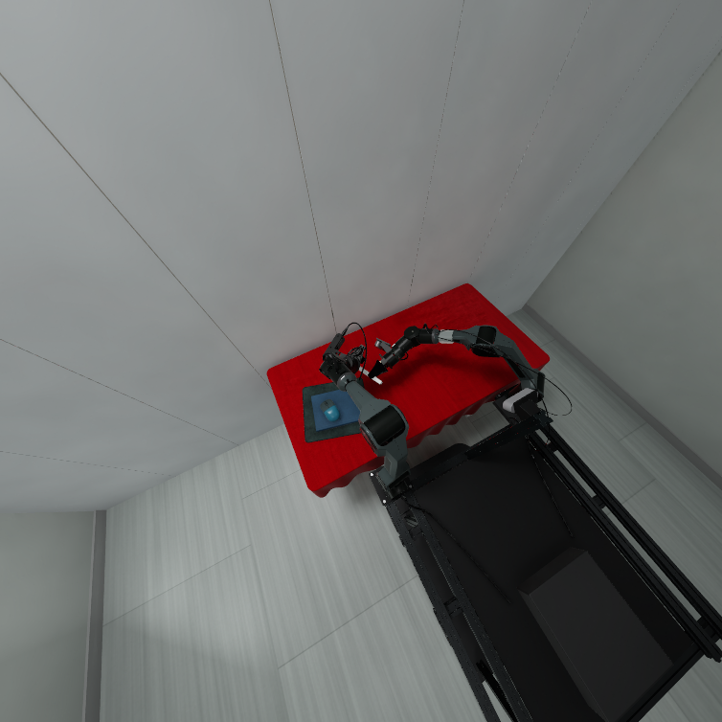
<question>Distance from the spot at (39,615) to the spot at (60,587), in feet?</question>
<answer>0.4</answer>
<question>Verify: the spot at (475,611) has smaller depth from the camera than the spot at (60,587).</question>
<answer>Yes.</answer>
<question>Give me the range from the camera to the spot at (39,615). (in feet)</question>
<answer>3.6</answer>
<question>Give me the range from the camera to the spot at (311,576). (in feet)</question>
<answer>4.4</answer>
